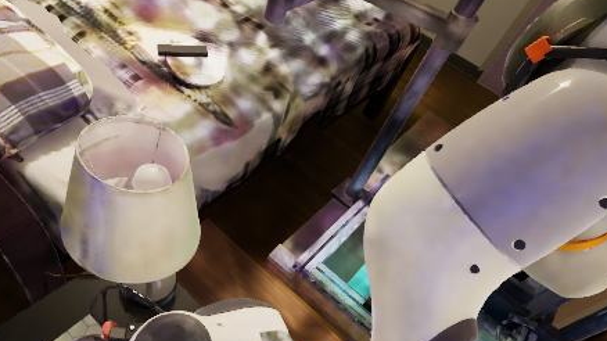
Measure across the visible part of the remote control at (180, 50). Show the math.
Actual size ≈ 16.5 cm
Edge pixels: (158, 50), (207, 51)
Size in pixels = √((207 − 158)² + (51 − 50)²) = 49 px
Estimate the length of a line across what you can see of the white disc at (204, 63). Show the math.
Actual size ≈ 20.2 cm
Edge pixels: (168, 63), (226, 63)
Size in pixels = 226 − 168 = 58 px
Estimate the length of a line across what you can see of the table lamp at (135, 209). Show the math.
Actual size ≈ 20.1 cm
Edge pixels: (66, 195), (199, 222)
Size in pixels = √((199 − 66)² + (222 − 195)²) = 136 px
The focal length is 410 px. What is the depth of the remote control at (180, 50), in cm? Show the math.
Distance = focal length × actual size / size in pixels = 410 × 16.5 / 49 = 138.1 cm
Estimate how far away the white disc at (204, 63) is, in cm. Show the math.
Distance = focal length × actual size / size in pixels = 410 × 20.2 / 58 = 142.8 cm
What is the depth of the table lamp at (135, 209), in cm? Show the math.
Distance = focal length × actual size / size in pixels = 410 × 20.1 / 136 = 60.6 cm
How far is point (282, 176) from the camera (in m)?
2.125
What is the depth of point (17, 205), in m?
0.794
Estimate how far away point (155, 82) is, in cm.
133.0
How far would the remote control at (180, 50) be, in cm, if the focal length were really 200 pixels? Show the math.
Distance = focal length × actual size / size in pixels = 200 × 16.5 / 49 = 67.3 cm
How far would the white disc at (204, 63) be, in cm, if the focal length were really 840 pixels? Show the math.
Distance = focal length × actual size / size in pixels = 840 × 20.2 / 58 = 292.6 cm
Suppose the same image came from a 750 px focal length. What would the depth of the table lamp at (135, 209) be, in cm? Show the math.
Distance = focal length × actual size / size in pixels = 750 × 20.1 / 136 = 110.8 cm
